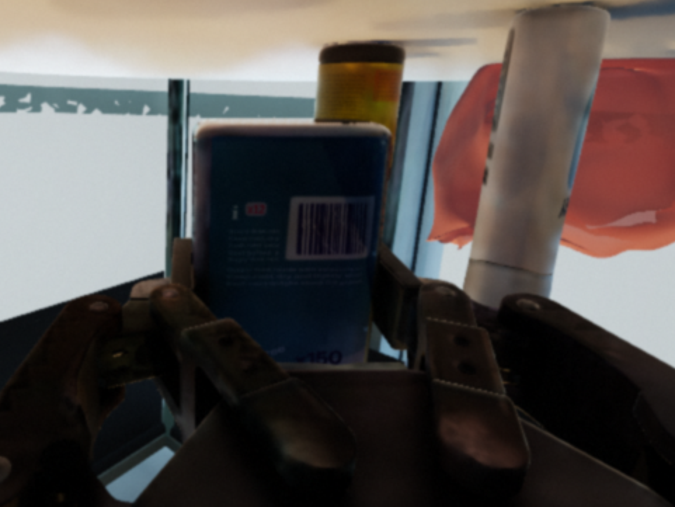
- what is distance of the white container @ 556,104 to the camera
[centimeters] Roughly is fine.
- Around 18 cm.
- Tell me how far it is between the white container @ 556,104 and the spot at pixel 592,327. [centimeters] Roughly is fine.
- Approximately 8 cm.
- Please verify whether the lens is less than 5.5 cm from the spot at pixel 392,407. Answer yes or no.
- No.
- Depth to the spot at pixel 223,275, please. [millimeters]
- That's 132 mm.
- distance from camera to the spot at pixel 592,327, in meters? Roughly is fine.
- Close to 0.13 m.
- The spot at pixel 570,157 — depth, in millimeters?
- Its depth is about 193 mm.
